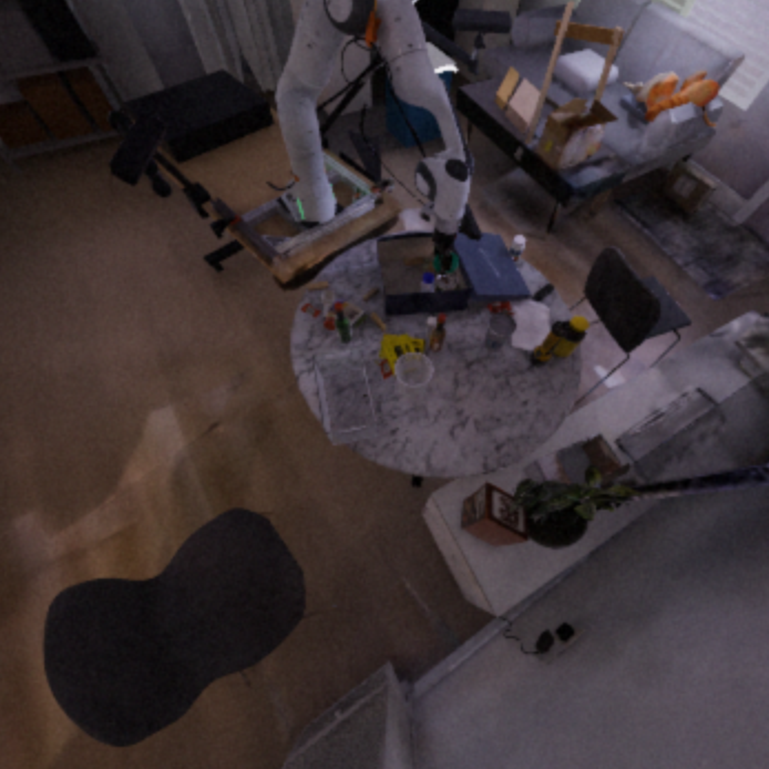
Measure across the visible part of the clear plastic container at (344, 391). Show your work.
Real size ≈ 16.2 cm
Opposite edges: (319, 400), (369, 390)
Apparent size = √((369 − 319)² + (400 − 390)²) = 51 px
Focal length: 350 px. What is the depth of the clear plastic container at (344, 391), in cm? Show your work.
Distance from the camera = focal length × real size / apparent size = 350 × 16.2 / 51 = 111.2 cm
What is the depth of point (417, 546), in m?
1.662
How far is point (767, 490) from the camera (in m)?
1.099
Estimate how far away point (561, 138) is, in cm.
216.6
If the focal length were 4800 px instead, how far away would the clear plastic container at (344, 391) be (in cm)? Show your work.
Distance from the camera = focal length × real size / apparent size = 4800 × 16.2 / 51 = 1524.7 cm
